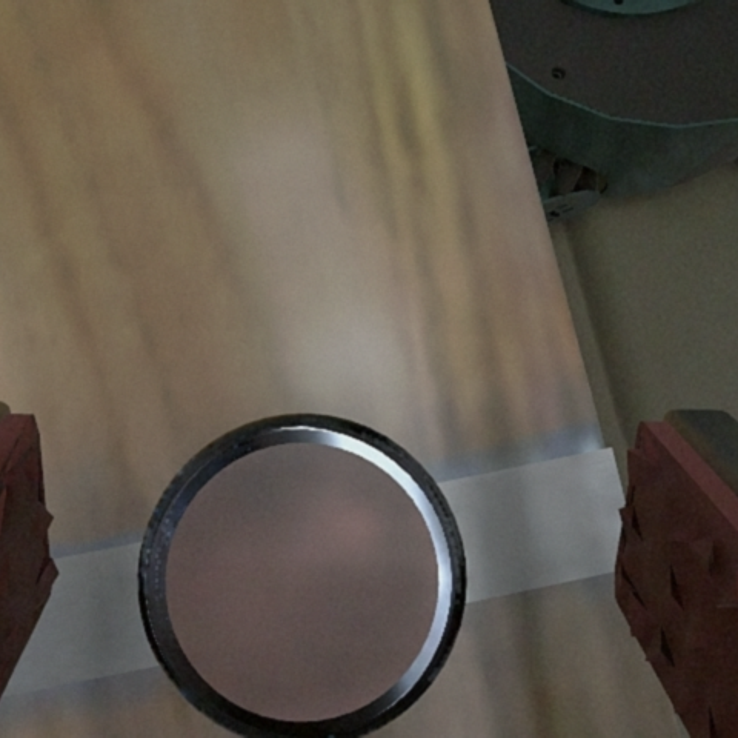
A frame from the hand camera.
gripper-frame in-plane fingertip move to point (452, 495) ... right 1.8 centimeters and down 2.4 centimeters
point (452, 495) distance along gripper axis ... 4.7 centimeters
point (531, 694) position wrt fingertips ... right 2.8 centimeters, down 4.9 centimeters and forward 3.6 centimeters
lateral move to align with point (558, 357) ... right 3.3 centimeters
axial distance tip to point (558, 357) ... 5.6 centimeters
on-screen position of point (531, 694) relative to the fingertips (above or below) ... below
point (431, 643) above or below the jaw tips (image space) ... below
